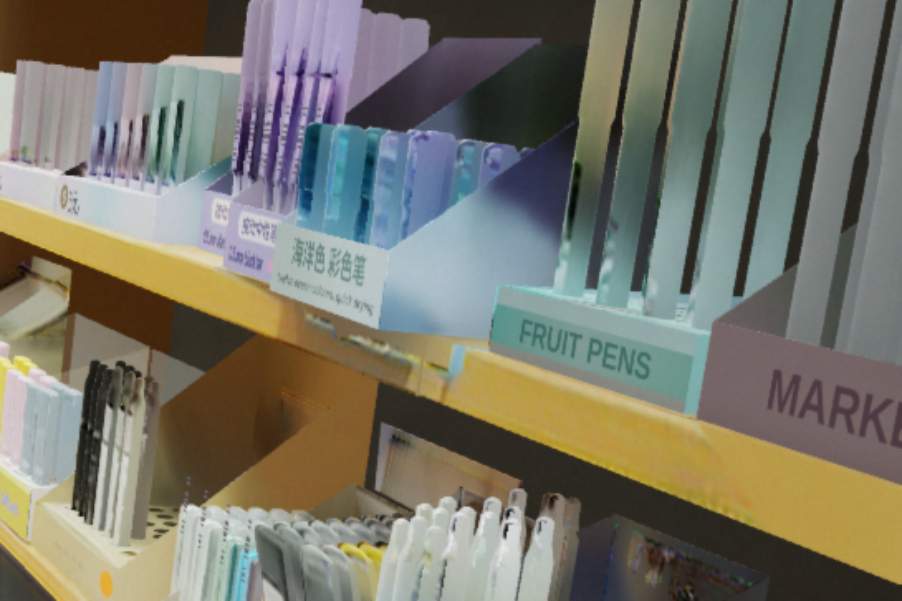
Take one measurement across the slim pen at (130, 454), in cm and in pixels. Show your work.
Physical size ≈ 9.8 cm
Endpoints: (121, 546), (139, 377)
Size in pixels = √((139 - 121)² + (546 - 377)²) = 170 px
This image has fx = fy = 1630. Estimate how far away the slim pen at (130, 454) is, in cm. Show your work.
Distance = focal length × physical size / size in pixels = 1630 × 9.8 / 170 = 94.0 cm
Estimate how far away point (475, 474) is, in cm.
84.0
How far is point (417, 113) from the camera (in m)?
0.85
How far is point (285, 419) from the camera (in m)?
1.02
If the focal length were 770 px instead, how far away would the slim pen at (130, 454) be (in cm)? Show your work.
Distance = focal length × physical size / size in pixels = 770 × 9.8 / 170 = 44.4 cm
